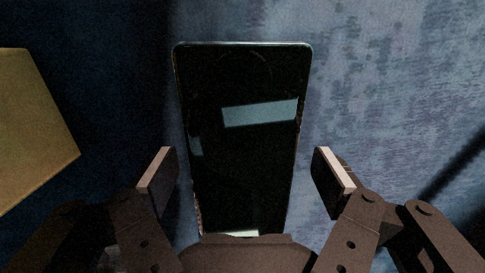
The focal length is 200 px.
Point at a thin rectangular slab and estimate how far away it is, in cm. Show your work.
Position in the image: (251, 120)
Endpoints: (184, 139), (299, 139)
Apparent size = 299 - 184 = 115 px
Physical size ≈ 7.5 cm
Distance = focal length × physical size / apparent size = 200 × 7.5 / 115 = 13.0 cm
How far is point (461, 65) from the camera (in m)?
0.12
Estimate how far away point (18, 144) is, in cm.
10.4
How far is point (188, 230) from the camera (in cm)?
19.0
